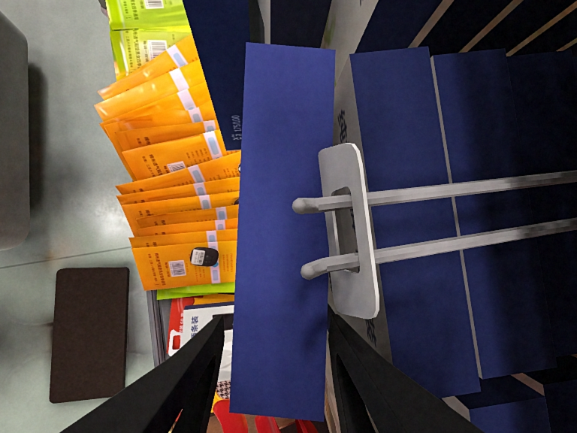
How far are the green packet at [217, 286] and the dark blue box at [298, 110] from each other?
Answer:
My estimate is 48.0 centimetres.
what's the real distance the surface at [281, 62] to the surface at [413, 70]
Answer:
Estimated: 4.9 centimetres.
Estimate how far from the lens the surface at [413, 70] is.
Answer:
Looks like 9.7 centimetres.
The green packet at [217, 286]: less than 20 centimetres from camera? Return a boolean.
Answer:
False
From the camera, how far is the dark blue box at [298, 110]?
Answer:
Somewhere near 9.0 centimetres.
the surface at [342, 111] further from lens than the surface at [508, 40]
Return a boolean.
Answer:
False
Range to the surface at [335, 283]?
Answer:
Roughly 8.6 centimetres from the viewpoint.
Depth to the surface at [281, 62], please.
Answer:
9.1 centimetres from the camera.
